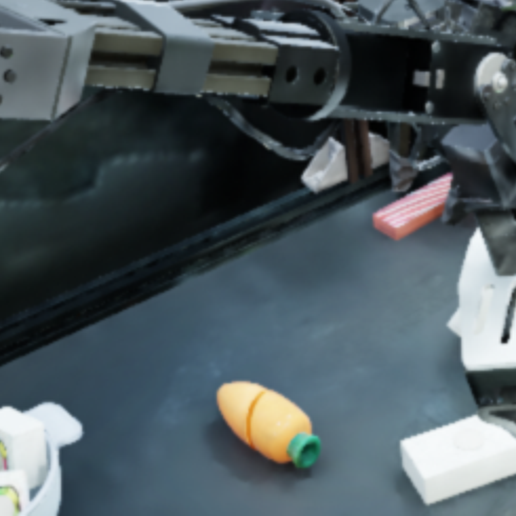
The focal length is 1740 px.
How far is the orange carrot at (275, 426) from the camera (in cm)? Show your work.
True size ≈ 4.7 cm
Edges: (253, 409), (315, 459)
Apparent size = sqrt((315 - 253)^2 + (459 - 409)^2) = 80 px
Distance = focal length * true size / apparent size = 1740 * 4.7 / 80 = 102.2 cm
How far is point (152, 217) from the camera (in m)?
1.194
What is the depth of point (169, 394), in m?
1.098
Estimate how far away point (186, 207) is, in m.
1.209
